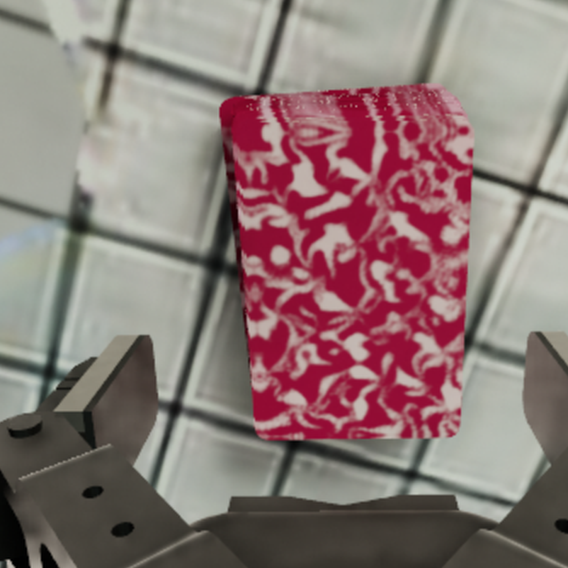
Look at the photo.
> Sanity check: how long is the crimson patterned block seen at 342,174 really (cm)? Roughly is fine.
Approximately 9 cm
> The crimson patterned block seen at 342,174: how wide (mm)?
Approximately 58 mm
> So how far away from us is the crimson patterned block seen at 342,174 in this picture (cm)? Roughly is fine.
Approximately 16 cm
